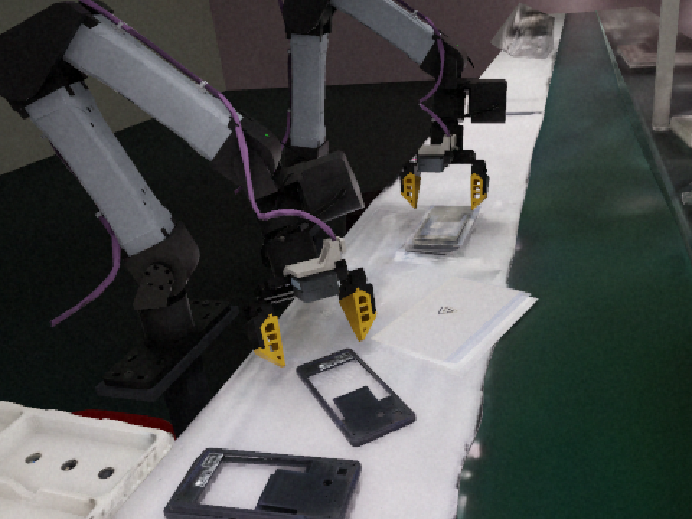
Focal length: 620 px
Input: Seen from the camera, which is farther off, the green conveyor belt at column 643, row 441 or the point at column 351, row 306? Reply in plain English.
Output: Of the green conveyor belt at column 643, row 441 and the point at column 351, row 306, the one sitting further away is the point at column 351, row 306.
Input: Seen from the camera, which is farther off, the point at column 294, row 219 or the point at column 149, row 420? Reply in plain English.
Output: Of the point at column 294, row 219 and the point at column 149, row 420, the one sitting further away is the point at column 149, row 420.
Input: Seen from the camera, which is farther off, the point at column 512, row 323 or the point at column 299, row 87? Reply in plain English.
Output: Of the point at column 512, row 323 and the point at column 299, row 87, the one sitting further away is the point at column 299, row 87.
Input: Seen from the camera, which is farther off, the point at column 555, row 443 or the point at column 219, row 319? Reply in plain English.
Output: Of the point at column 555, row 443 and the point at column 219, row 319, the one sitting further away is the point at column 219, row 319.
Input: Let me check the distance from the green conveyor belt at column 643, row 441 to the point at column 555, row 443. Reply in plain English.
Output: The vector from the green conveyor belt at column 643, row 441 to the point at column 555, row 443 has a length of 0.081 meters.
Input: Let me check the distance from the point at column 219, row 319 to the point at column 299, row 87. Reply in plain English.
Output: The real-world distance between the point at column 219, row 319 and the point at column 299, row 87 is approximately 0.453 meters.
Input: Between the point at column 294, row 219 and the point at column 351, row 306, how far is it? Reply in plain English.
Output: The direct distance between the point at column 351, row 306 and the point at column 294, row 219 works out to 0.124 meters.
